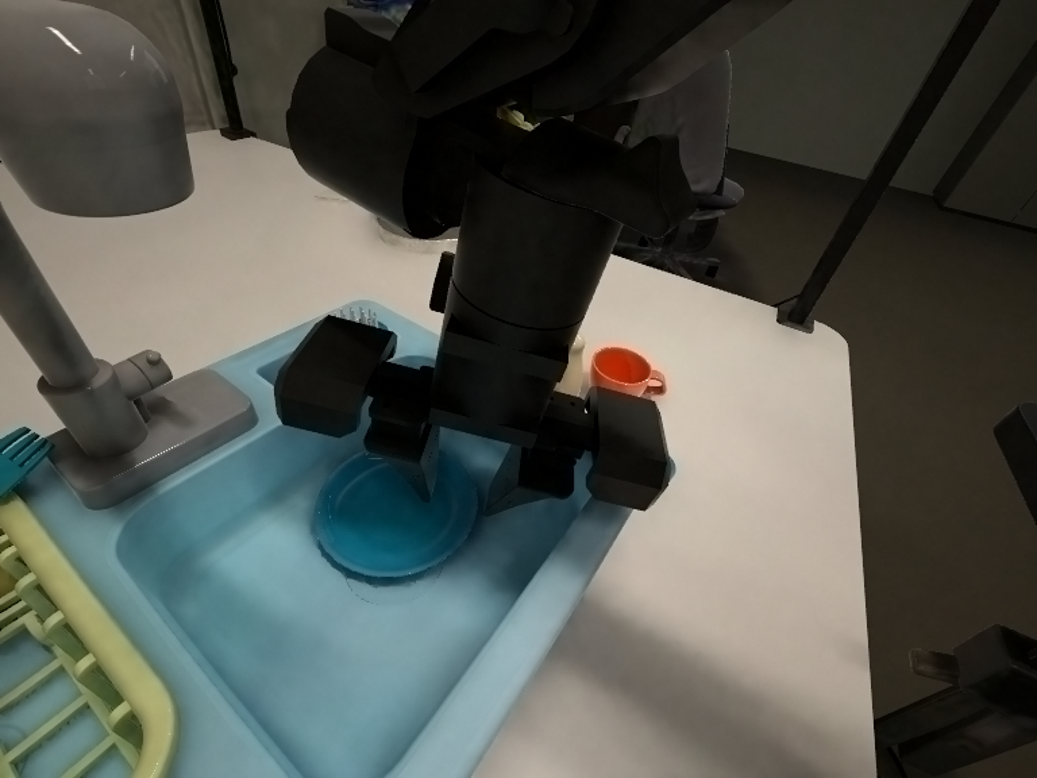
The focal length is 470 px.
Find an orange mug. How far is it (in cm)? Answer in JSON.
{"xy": [631, 376], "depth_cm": 47.5}
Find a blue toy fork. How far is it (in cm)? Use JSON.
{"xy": [15, 469], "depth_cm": 20.5}
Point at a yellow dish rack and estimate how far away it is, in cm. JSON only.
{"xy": [93, 634], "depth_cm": 17.2}
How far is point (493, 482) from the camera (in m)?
0.280
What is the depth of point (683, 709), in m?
0.270
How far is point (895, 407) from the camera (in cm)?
162.9
